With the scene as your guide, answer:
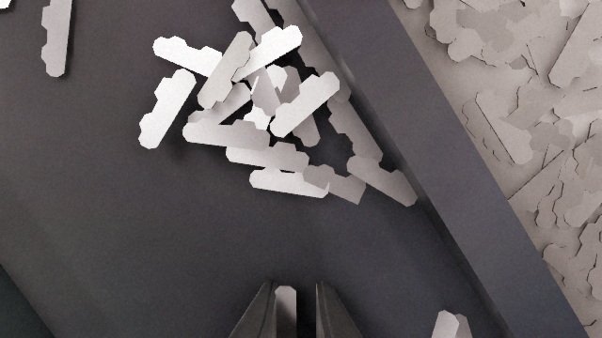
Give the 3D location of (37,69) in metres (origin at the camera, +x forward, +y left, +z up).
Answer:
(0.061, 0.054, 0.020)

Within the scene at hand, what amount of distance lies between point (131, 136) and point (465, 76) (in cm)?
6.8

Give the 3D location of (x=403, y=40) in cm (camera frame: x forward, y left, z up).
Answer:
(5.2, -1.8, 2.3)

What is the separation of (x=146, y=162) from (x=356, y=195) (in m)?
0.04

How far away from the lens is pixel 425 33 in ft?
0.18

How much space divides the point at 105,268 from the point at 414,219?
0.221 ft

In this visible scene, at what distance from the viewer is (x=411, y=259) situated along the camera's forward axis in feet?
0.21

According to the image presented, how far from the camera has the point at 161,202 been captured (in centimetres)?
6.3

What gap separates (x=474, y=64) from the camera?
0.06 metres

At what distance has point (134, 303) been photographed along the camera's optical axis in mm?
65

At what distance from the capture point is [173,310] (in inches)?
2.55

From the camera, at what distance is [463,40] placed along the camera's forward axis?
0.180ft

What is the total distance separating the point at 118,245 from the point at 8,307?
0.02 metres

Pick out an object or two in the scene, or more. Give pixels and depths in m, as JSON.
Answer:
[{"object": "small grey flat strip", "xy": [53, 13], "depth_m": 0.059}]

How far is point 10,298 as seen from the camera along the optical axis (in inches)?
2.44
